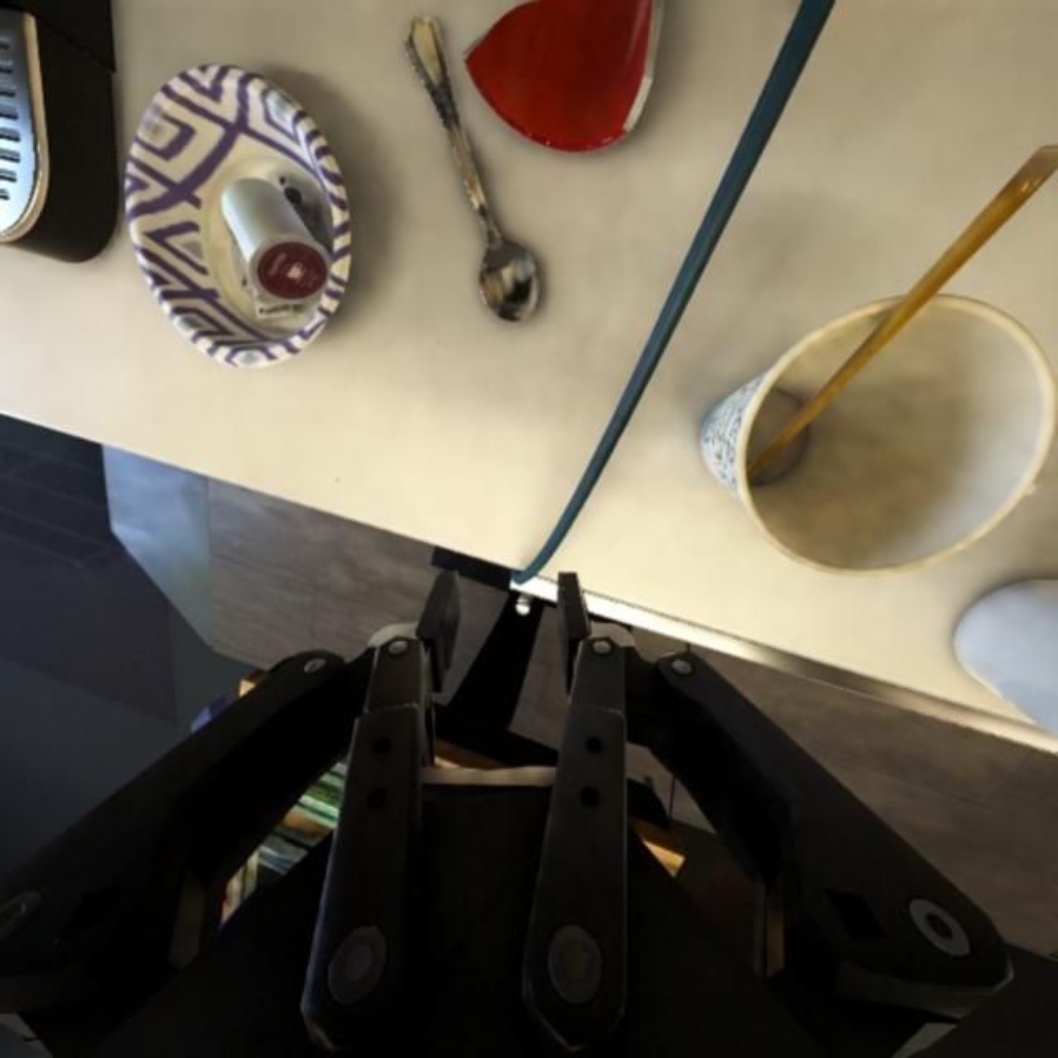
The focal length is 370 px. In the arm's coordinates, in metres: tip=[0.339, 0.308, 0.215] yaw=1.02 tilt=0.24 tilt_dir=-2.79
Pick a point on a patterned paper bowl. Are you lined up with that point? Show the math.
Patterned paper bowl: pixel (194, 116)
Spot straight below the gripper: (554, 513)
Gap right in the image ≈ -0.209 m
Gap up in the image ≈ 0.231 m
Image right, in the arm's axes = (cos(yaw), sin(yaw)) = (cos(1.02), sin(1.02)) = (0.523, 0.852)
Image up, in the arm's axes = (-sin(yaw), cos(yaw)) = (-0.852, 0.523)
Move = gap right × image right + gap up × image up = -0.209 × (0.523, 0.852) + 0.231 × (-0.852, 0.523) = (-0.306, -0.057) m
New position = tip + move = (0.339, 0.308) + (-0.306, -0.057) = (0.033, 0.251) m
Length of the move = √((-0.306)² + (-0.057)²) = 0.311 m
Lined up (within 0.02 m)? 0.311 ≥ 0.02, so no
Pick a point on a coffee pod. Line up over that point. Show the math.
Coffee pod: pixel (270, 243)
Spot straight below the gripper: (554, 513)
Gap right in the image ≈ -0.155 m
Gap up in the image ≈ 0.157 m
Image right, in the arm's axes = (cos(yaw), sin(yaw)) = (cos(1.02), sin(1.02)) = (0.523, 0.852)
Image up, in the arm's axes = (-sin(yaw), cos(yaw)) = (-0.852, 0.523)
Move = gap right × image right + gap up × image up = -0.155 × (0.523, 0.852) + 0.157 × (-0.852, 0.523) = (-0.215, -0.050) m
New position = tip + move = (0.339, 0.308) + (-0.215, -0.050) = (0.124, 0.258) m
Length of the move = √((-0.215)² + (-0.050)²) = 0.221 m
Lined up to begin with (within 0.02 m)? 0.221 ≥ 0.02, so no
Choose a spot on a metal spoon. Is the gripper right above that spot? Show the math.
Metal spoon: pixel (506, 290)
Spot straight below the gripper: (554, 513)
Gap right in the image ≈ -0.033 m
Gap up in the image ≈ 0.142 m
Image right, in the arm's axes = (cos(yaw), sin(yaw)) = (cos(1.02), sin(1.02)) = (0.523, 0.852)
Image up, in the arm's axes = (-sin(yaw), cos(yaw)) = (-0.852, 0.523)
Move = gap right × image right + gap up × image up = -0.033 × (0.523, 0.852) + 0.142 × (-0.852, 0.523) = (-0.138, 0.046) m
New position = tip + move = (0.339, 0.308) + (-0.138, 0.046) = (0.201, 0.354) m
Length of the move = √((-0.138)² + 0.046²) = 0.145 m
Lined up (within 0.02 m)? 0.145 ≥ 0.02, so no
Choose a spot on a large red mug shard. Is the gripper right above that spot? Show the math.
Large red mug shard: pixel (561, 93)
Spot straight below the gripper: (554, 513)
Gap right in the image ≈ -0.001 m
Gap up in the image ≈ 0.231 m
Image right, in the arm's axes = (cos(yaw), sin(yaw)) = (cos(1.02), sin(1.02)) = (0.523, 0.852)
Image up, in the arm's axes = (-sin(yaw), cos(yaw)) = (-0.852, 0.523)
Move = gap right × image right + gap up × image up = -0.001 × (0.523, 0.852) + 0.231 × (-0.852, 0.523) = (-0.197, 0.120) m
New position = tip + move = (0.339, 0.308) + (-0.197, 0.120) = (0.142, 0.428) m
Length of the move = √((-0.197)² + 0.120²) = 0.231 m
Lined up (within 0.02 m)? 0.231 ≥ 0.02, so no
